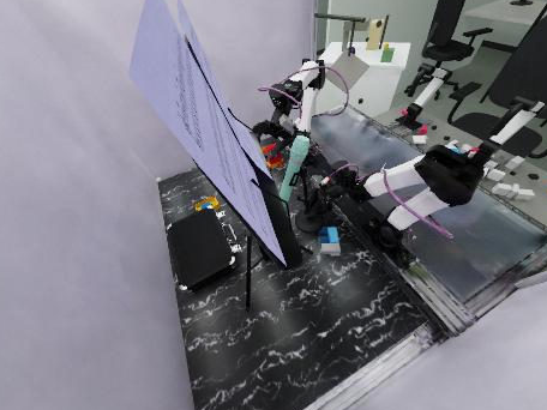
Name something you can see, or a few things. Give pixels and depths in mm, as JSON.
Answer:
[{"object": "black microphone stand", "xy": [304, 225], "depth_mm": 807}, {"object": "mint green microphone", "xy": [301, 146], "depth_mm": 515}, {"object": "black case", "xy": [196, 243], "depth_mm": 808}, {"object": "sheet music", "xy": [154, 67], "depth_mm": 100}]

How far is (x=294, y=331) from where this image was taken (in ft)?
2.170

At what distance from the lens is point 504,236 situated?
2.475 feet

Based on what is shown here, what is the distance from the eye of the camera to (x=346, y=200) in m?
0.922

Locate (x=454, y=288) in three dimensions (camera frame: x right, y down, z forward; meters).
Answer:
(0.582, 0.268, 0.679)

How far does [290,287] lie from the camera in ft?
2.421

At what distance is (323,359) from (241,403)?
0.816 feet

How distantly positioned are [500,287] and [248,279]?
809mm

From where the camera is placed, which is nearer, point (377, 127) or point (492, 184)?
point (492, 184)

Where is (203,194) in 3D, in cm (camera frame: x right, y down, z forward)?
(-35.7, -5.3, 104.1)

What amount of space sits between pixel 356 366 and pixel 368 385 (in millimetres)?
76

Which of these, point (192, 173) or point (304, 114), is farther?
point (192, 173)

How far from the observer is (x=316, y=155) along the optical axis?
1.114m

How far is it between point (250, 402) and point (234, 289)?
0.297 metres

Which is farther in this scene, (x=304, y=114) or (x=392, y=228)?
(x=304, y=114)

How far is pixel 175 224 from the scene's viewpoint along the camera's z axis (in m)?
0.873

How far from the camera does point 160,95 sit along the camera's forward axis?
0.093 m

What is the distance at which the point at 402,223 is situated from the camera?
637 mm
